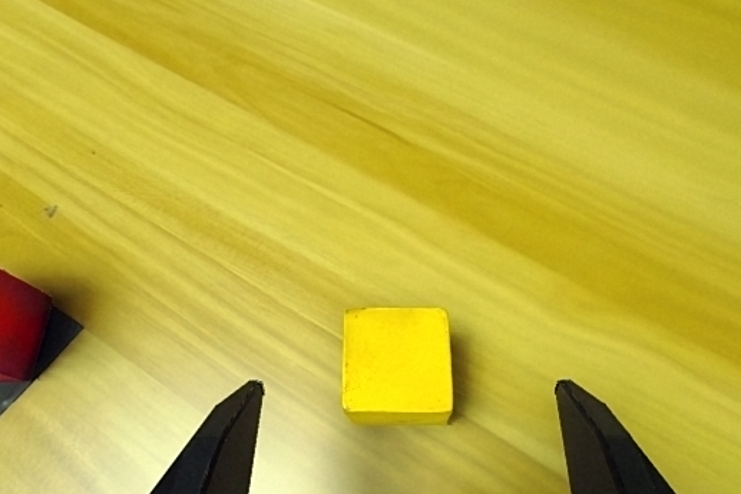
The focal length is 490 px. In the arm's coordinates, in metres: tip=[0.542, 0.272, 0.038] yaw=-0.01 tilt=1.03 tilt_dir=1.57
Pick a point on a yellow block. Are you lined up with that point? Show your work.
Yellow block: pixel (374, 380)
Going straight down, the gripper lands at: (404, 410)
Offset right in the picture ≈ -0.010 m
Offset up in the picture ≈ 0.010 m
Picture right, in the arm's axes = (cos(yaw), sin(yaw)) = (cos(-0.01), sin(-0.01)) = (1.000, -0.010)
Picture up, in the arm's axes = (-sin(yaw), cos(yaw)) = (0.010, 1.000)
Move = offset right * picture right + offset up * picture up = -0.010 * (1.000, -0.010) + 0.010 * (0.010, 1.000) = (-0.010, 0.010) m
Goal = tip + move = (0.542, 0.272) + (-0.010, 0.010) = (0.532, 0.282) m
Distance to move = sqrt((-0.010)^2 + 0.010^2) = 0.014 m
Lined up (within 0.02 m)? 0.014 < 0.02, so yes
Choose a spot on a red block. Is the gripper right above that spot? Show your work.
Red block: pixel (10, 317)
Going straight down, the gripper lands at: (404, 410)
Offset right in the picture ≈ -0.161 m
Offset up in the picture ≈ 0.039 m
Picture right, in the arm's axes = (cos(yaw), sin(yaw)) = (cos(-0.01), sin(-0.01)) = (1.000, -0.010)
Picture up, in the arm's axes = (-sin(yaw), cos(yaw)) = (0.010, 1.000)
Move = offset right * picture right + offset up * picture up = -0.161 * (1.000, -0.010) + 0.039 * (0.010, 1.000) = (-0.161, 0.041) m
Goal = tip + move = (0.542, 0.272) + (-0.161, 0.041) = (0.381, 0.313) m
Distance to move = sqrt((-0.161)^2 + 0.041^2) = 0.166 m
Lined up (within 0.02 m)? 0.166 >= 0.02, so no
